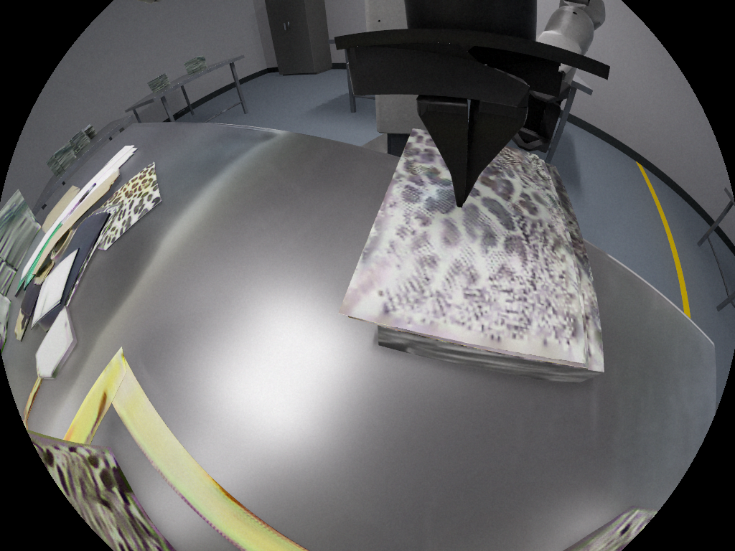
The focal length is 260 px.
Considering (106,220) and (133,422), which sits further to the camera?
(106,220)

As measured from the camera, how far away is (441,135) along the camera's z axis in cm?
9.4

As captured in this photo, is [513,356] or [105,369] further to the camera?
[105,369]

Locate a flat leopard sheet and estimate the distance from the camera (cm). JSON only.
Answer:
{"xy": [133, 199], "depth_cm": 25.7}

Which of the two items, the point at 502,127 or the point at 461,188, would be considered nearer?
the point at 502,127

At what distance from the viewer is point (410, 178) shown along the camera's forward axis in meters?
0.168

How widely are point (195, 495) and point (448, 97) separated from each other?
0.775 feet

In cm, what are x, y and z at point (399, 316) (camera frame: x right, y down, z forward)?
(1.4, 1.8, 11.2)

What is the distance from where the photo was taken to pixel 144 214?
0.747 ft

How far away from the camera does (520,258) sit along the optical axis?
125 millimetres

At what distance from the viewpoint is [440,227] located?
140mm

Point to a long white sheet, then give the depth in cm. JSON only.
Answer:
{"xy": [107, 167], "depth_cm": 39.1}

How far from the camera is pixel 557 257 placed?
12.4 cm

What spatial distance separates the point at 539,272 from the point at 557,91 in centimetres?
10.0

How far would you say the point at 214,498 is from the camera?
0.086m

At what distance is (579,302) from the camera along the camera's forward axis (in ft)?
0.351

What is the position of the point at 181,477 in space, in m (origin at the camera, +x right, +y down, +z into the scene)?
(-0.110, 0.120, 0.090)

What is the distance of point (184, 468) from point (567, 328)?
22.6 cm

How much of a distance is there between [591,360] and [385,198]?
0.153 metres
